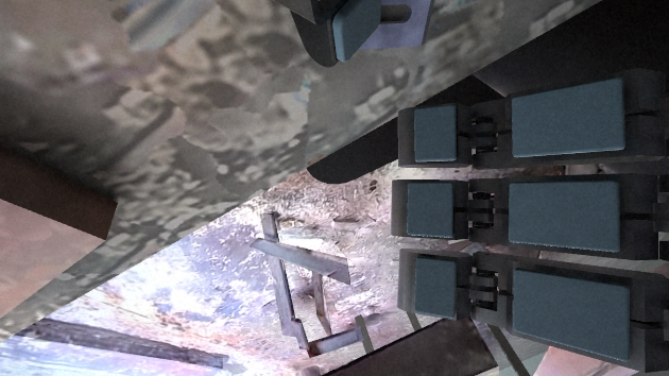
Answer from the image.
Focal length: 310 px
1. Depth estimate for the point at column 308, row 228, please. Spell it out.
One thousand three hundred seventy-four millimetres.
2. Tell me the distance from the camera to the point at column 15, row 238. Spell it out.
One hundred eighteen millimetres.
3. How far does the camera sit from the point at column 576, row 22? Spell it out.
Two hundred thirty millimetres.
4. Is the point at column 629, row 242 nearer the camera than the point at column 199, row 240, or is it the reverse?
The point at column 629, row 242.
